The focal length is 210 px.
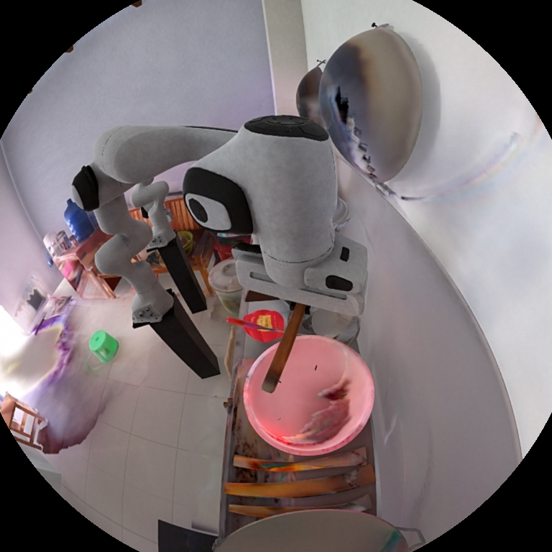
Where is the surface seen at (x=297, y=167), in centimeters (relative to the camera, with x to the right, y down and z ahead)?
(1.6, -7.9, 14.1)

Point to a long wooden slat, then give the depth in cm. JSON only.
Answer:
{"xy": [267, 491], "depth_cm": 28.2}

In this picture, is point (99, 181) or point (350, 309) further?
point (99, 181)

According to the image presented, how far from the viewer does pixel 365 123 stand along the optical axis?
0.239 meters

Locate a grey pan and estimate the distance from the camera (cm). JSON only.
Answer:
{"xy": [387, 123], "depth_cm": 21.4}

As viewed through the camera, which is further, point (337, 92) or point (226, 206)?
point (337, 92)

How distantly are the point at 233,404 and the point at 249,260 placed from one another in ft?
1.296

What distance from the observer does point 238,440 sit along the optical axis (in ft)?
1.261

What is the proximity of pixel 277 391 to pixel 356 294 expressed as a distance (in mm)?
341

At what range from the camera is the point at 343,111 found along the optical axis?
0.251m

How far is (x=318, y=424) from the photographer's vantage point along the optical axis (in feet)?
1.256

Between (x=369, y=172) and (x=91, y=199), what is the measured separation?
576mm

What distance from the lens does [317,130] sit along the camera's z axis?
0.138 meters

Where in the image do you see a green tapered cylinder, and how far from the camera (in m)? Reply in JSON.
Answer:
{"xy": [106, 343], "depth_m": 1.323}

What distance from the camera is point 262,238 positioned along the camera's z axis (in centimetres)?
21.9

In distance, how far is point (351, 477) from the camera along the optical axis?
0.945 ft

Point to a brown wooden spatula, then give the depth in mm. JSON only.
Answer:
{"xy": [285, 345], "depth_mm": 312}

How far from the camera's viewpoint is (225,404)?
0.462 metres

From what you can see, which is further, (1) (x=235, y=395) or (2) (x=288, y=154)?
(1) (x=235, y=395)

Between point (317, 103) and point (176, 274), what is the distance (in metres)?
1.348

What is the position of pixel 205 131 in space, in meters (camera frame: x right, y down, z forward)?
(-0.113, -0.232, 0.271)
